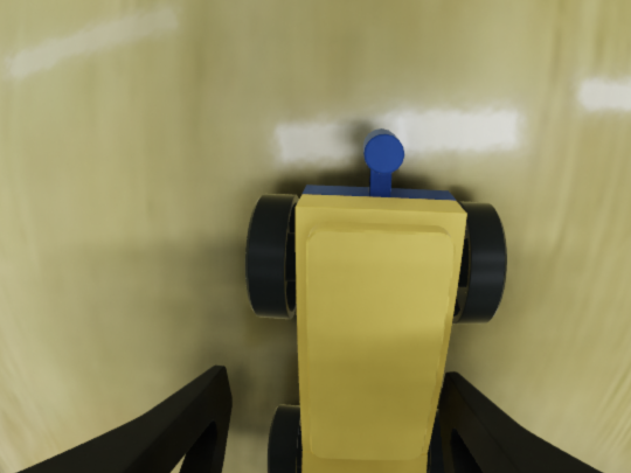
The image puts the spot at pixel (404,258) at a depth of 7.1 centimetres.
Between the spot at pixel (417,374) and the spot at pixel (277,425), the one closer to the camera is the spot at pixel (417,374).
The spot at pixel (345,392) and the spot at pixel (277,425) are 3.6 centimetres apart.
